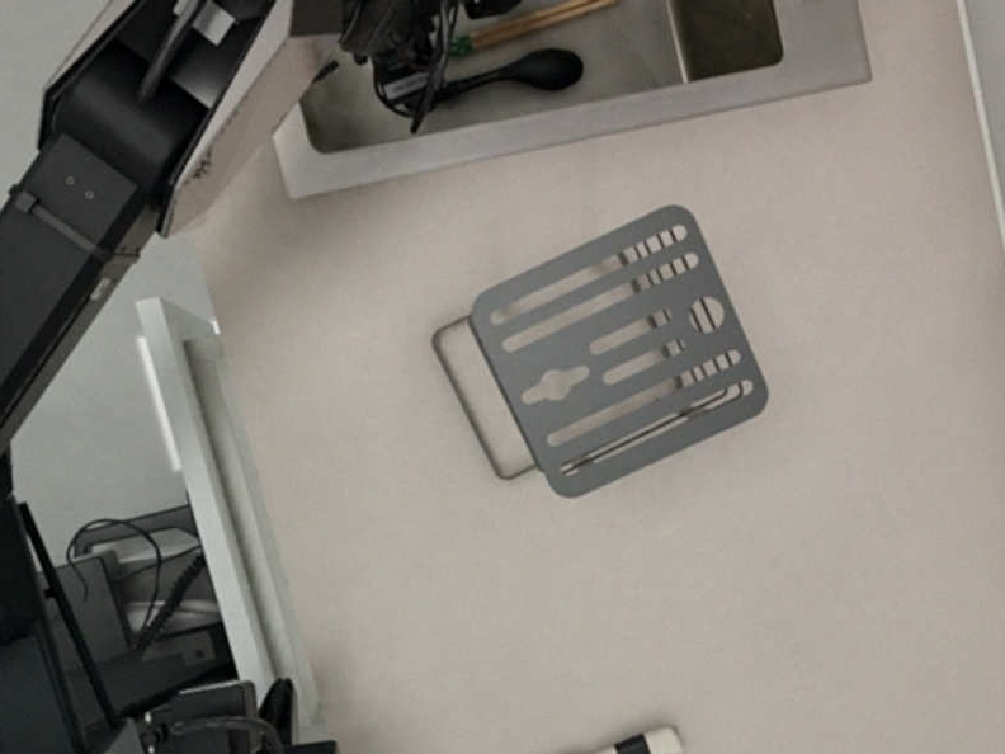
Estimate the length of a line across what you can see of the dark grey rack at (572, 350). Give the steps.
Physical size: about 11.7 cm
Edge pixels: (552, 259), (649, 465)
Size in the image = sqrt((649 - 552)^2 + (465 - 259)^2) = 228 px
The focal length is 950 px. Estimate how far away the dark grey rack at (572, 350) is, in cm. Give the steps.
Depth = focal length * physical size / size in the image = 950 * 11.7 / 228 = 48.8 cm
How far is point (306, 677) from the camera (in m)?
0.768
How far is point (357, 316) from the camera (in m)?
0.668
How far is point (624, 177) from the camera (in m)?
0.697
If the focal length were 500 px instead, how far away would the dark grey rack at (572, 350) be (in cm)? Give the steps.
Depth = focal length * physical size / size in the image = 500 * 11.7 / 228 = 25.7 cm
